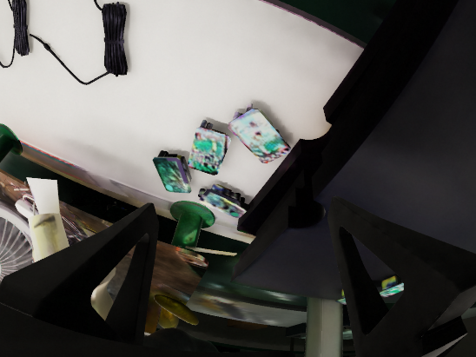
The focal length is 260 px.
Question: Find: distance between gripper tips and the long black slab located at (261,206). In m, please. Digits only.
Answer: 0.219

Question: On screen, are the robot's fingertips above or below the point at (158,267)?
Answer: above

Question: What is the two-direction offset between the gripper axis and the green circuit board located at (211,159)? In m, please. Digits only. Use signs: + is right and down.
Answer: [-0.030, 0.064]

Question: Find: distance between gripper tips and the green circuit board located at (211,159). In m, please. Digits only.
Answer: 0.178

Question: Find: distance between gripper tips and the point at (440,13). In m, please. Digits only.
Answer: 0.149

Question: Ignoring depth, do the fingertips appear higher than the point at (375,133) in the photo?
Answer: no

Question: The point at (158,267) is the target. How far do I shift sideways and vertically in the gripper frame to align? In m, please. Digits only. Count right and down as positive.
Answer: [-0.136, 0.280]

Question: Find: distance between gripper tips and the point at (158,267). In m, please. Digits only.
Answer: 0.355

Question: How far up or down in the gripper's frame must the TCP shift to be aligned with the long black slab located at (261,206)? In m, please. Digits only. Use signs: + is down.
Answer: 0.137

